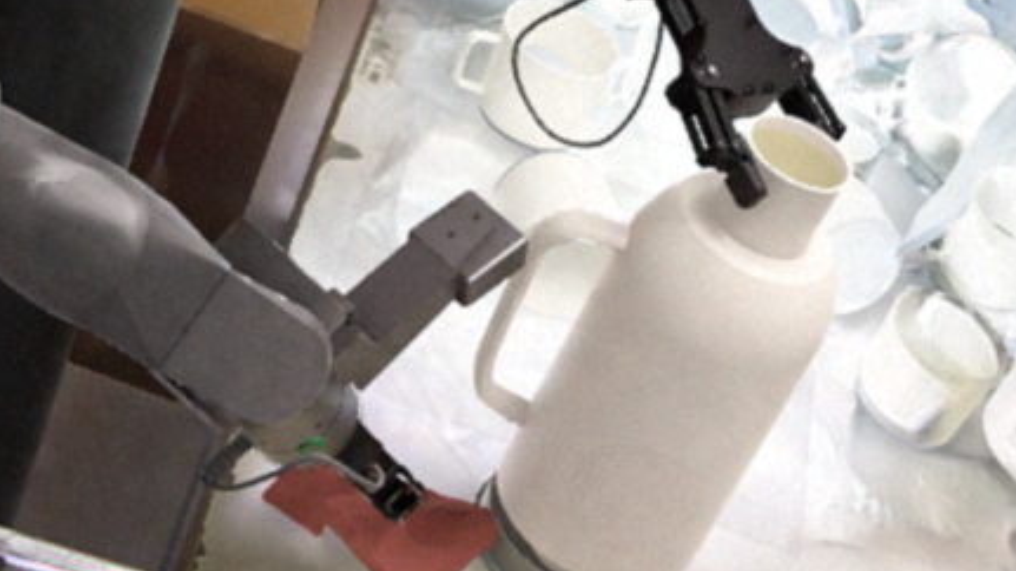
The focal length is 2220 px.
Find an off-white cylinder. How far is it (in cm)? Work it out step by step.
Position in the image: (932, 345)
Opposite edges: (884, 434), (969, 306)
Size in the image = √((969 - 884)² + (434 - 306)²) = 154 px
True size ≈ 11.3 cm
Distance from the camera = focal length × true size / size in the image = 2220 × 11.3 / 154 = 162.9 cm
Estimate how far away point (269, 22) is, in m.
1.538
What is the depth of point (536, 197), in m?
1.461
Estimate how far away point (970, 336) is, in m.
1.596
